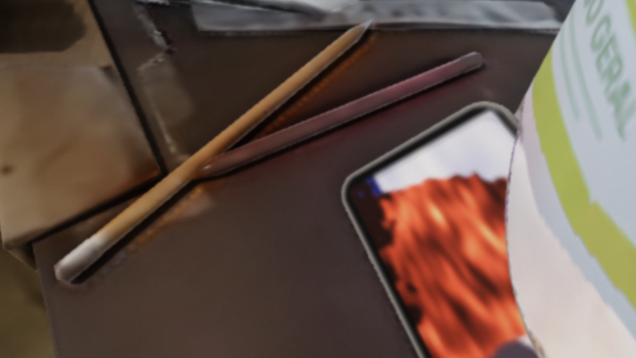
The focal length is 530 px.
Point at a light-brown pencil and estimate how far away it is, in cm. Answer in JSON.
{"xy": [153, 199], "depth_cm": 20.3}
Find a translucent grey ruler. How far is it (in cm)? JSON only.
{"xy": [457, 21], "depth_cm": 29.7}
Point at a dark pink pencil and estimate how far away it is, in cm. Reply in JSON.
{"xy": [249, 153], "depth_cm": 22.1}
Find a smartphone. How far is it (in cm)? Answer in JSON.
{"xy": [439, 208], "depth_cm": 18.6}
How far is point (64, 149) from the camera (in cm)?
21.5
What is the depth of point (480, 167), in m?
0.181
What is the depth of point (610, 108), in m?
0.120
